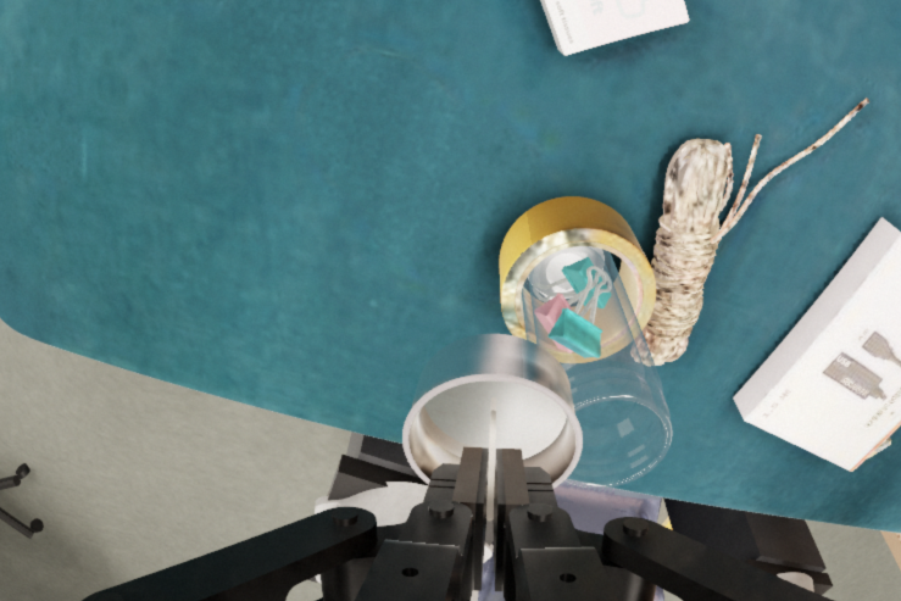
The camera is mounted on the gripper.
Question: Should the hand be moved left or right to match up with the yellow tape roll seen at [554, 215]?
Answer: right

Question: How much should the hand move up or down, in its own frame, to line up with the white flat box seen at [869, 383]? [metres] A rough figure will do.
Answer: down by 0.05 metres

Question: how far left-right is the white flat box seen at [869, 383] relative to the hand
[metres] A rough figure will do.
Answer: right by 0.33 metres

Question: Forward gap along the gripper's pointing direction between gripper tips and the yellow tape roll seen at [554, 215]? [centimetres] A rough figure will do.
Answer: about 23 centimetres

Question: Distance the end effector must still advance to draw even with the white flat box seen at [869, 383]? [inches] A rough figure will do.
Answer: about 12 inches

